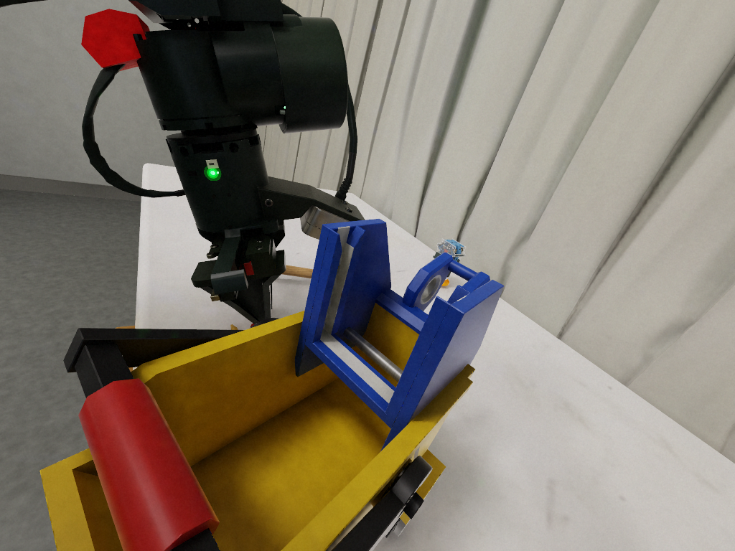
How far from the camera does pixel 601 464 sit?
279 mm

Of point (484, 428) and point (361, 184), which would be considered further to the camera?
point (361, 184)

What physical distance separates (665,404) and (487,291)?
0.47 meters

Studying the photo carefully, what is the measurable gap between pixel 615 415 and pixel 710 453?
104 mm

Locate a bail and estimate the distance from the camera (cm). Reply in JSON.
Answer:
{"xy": [128, 425], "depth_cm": 7.1}

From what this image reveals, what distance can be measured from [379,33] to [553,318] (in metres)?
0.87

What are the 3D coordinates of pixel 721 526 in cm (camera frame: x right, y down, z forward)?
(29.9, 21.2, 25.7)

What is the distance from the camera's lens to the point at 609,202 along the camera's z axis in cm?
43.1

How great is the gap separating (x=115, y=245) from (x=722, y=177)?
2204mm

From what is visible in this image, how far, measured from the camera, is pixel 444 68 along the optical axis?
664mm

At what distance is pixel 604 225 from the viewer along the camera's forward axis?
1.433 ft

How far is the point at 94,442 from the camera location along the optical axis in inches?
2.78

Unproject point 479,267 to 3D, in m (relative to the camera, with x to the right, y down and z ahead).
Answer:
(0.223, -0.016, 0.604)

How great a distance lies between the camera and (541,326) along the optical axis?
1.675ft

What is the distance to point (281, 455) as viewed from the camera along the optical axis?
154 mm

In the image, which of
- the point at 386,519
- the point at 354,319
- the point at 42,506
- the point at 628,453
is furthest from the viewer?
the point at 42,506

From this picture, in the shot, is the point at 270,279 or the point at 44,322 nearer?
the point at 270,279

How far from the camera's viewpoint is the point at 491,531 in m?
0.20
